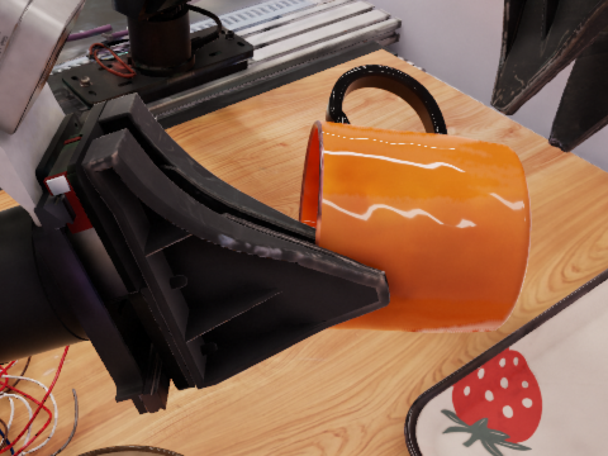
**Question:** Range to the orange mug at (376, 205), in centimeters? Number only.
**Answer:** 31.1

**Question:** What's the distance from my viewpoint to the point at (563, 400), in centimeters? Number only.
**Answer:** 54.5

**Question:** So how far away from us is the point at (267, 20) in this picture, in centimeters? Number only.
**Answer:** 97.9

**Question:** quick q: the point at (465, 255) under 48 centimeters from the cam?
**Answer:** yes

**Question:** does the camera sit more than 19 centimeters from the point at (469, 278)
**Answer:** yes

**Question:** Estimate depth: the point at (155, 388). (Unit: centimeters) Number only.
**Answer:** 28.8

**Question:** Now find how far the orange mug at (376, 205) is from the point at (155, 388). (Unit: centimeters) Number only.
**Answer:** 10.7

